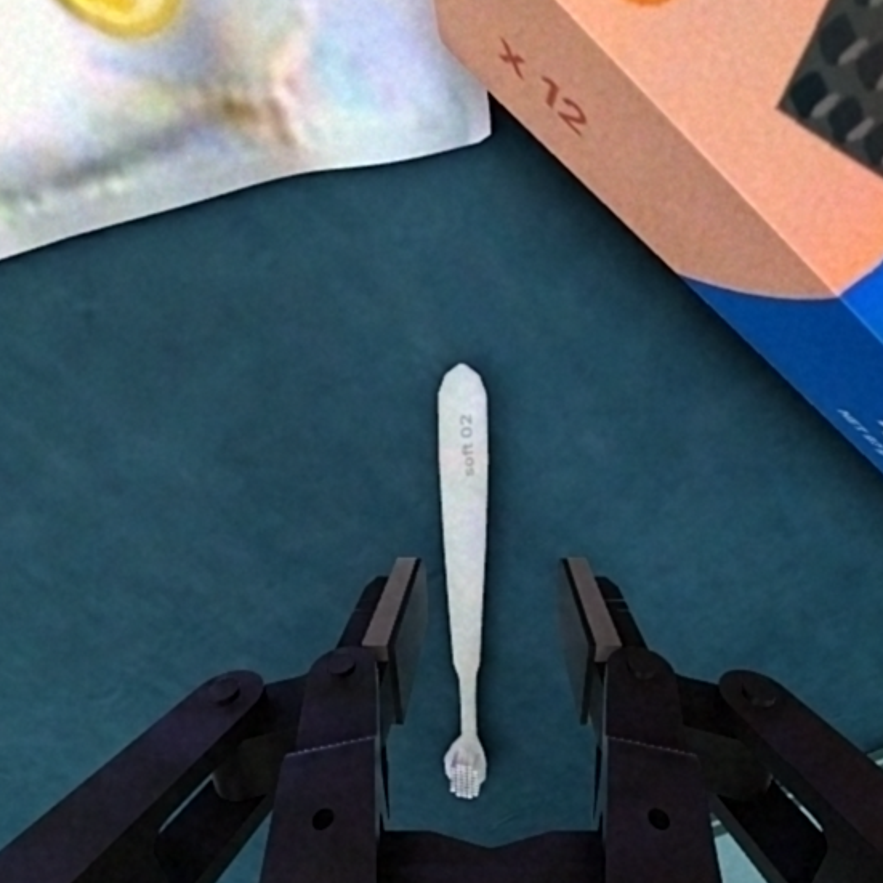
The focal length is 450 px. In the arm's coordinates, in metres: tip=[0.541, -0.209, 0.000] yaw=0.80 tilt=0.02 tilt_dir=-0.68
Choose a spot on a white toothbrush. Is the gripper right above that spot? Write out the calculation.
White toothbrush: at (467, 608)
Going straight down, the gripper lands at: (491, 524)
Offset right in the picture ≈ -0.008 m
Offset up in the picture ≈ -0.030 m
Picture right, in the arm's axes = (cos(yaw), sin(yaw)) = (cos(0.80), sin(0.80)) = (0.697, 0.717)
Picture up, in the arm's axes = (-sin(yaw), cos(yaw)) = (-0.717, 0.697)
Move = offset right × picture right + offset up × picture up = -0.008 × (0.697, 0.717) + (-0.030) × (-0.717, 0.697) = (0.016, -0.027) m
Target = tip + move = (0.541, -0.209) + (0.016, -0.027) = (0.557, -0.236) m
Length of the move = √(0.016² + (-0.027)²) = 0.031 m
Lined up (within 0.02 m)? 0.031 ≥ 0.02, so no
